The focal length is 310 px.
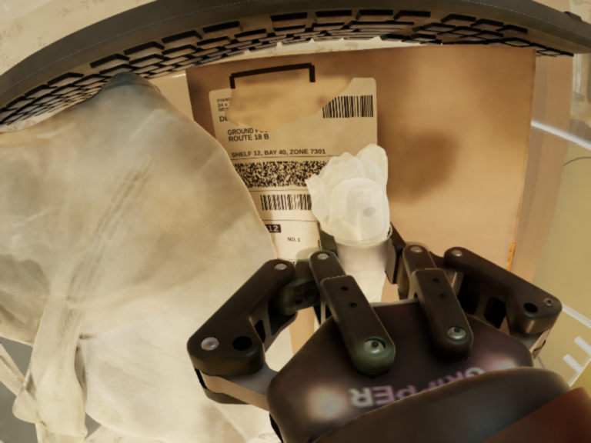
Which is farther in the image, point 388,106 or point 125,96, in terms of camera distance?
point 388,106

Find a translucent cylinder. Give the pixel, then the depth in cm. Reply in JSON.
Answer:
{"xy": [353, 204], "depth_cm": 14.0}

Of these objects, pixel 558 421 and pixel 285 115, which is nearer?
pixel 558 421

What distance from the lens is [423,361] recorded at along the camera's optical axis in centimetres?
7.5

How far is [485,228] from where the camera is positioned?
0.175 m

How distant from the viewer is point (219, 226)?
0.147m

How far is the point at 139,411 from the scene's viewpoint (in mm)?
110

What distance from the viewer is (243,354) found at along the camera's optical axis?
0.079 m

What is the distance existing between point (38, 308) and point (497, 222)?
0.258 m

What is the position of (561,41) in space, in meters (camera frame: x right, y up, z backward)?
(0.162, 0.110, -0.112)

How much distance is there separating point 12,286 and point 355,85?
197 mm

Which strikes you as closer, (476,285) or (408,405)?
(408,405)

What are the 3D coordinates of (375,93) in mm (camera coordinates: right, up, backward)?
(44, 71, -155)

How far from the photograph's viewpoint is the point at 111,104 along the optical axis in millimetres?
131

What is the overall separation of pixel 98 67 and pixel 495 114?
212 millimetres

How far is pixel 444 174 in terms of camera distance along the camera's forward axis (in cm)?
17.0

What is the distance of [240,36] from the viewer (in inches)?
5.07

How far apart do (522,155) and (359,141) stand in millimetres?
104
